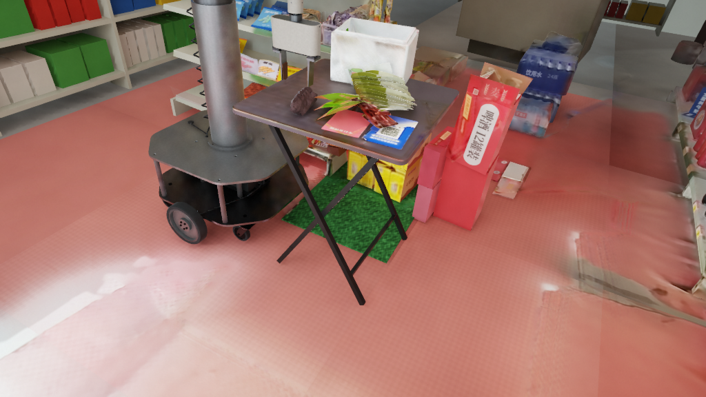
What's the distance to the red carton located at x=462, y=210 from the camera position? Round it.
2.0 m or so.

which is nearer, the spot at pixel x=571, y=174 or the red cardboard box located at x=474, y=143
The red cardboard box located at x=474, y=143, it seems.

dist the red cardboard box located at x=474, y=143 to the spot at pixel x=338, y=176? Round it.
Just about 0.8 m.

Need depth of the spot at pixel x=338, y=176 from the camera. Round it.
That's 2.4 m.

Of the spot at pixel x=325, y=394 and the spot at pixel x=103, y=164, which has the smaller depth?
The spot at pixel x=325, y=394, I think.

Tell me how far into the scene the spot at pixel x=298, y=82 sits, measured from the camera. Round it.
The depth is 1.5 m.

